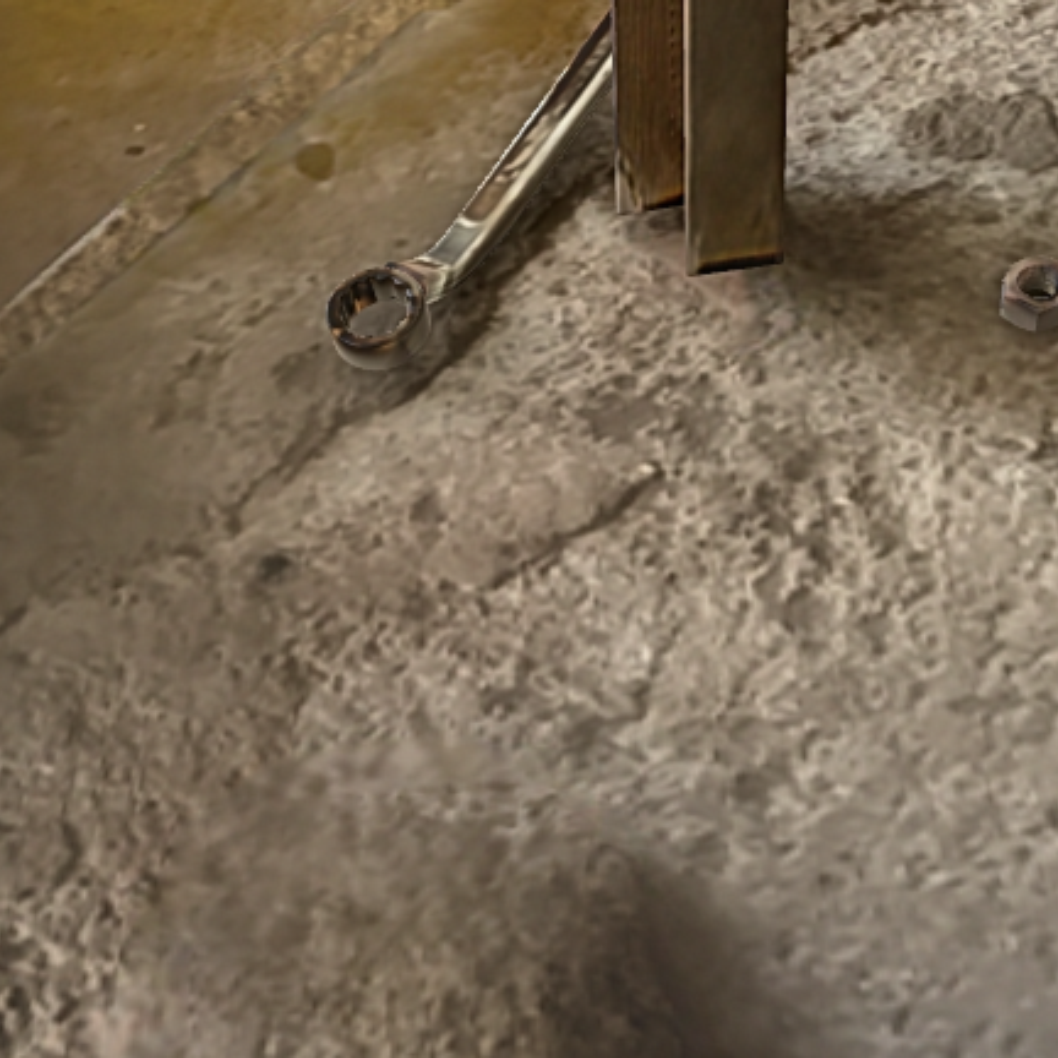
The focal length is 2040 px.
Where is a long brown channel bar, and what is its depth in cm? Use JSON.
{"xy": [704, 94], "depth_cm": 48.7}
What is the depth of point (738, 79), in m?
0.49
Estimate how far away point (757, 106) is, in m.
0.49
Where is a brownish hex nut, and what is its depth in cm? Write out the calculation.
Pixel: (1051, 280)
Opposite edges: (1038, 254), (1038, 330)
Size in the image = 330 - 254 = 76 px
Actual size: about 2.0 cm
Distance = focal length * actual size / size in the image = 2040 * 2.0 / 76 = 53.7 cm
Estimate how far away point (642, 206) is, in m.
0.55
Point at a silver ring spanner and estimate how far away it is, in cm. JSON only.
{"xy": [547, 128], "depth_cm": 56.9}
